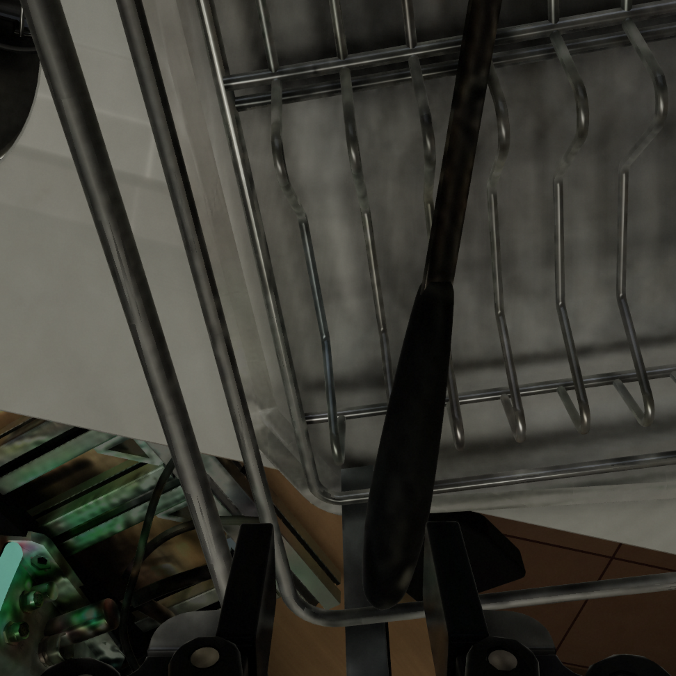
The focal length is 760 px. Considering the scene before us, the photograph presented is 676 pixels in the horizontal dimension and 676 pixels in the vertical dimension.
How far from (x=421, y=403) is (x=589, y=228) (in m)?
0.11

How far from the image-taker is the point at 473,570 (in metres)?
0.68

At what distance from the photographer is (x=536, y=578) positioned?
65.61 inches

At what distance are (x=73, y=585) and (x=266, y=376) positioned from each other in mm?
377

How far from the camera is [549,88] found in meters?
0.29

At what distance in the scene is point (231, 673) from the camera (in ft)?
0.40

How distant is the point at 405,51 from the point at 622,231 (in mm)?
105

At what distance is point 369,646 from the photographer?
29.7 cm

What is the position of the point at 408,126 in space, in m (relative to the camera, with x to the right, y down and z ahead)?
(0.027, -0.081, 0.293)

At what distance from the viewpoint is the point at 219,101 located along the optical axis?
0.27m

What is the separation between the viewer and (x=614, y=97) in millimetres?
288

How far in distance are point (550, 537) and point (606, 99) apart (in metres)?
1.46

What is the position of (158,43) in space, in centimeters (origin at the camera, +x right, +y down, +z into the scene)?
(-6.6, -10.8, 28.0)

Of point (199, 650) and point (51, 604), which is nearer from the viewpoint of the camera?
point (199, 650)

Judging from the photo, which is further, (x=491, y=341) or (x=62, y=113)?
(x=491, y=341)

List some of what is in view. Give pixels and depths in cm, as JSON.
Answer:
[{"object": "large spoon", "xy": [398, 463], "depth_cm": 27.1}]

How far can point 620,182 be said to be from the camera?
0.905 feet

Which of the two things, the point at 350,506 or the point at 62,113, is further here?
the point at 350,506
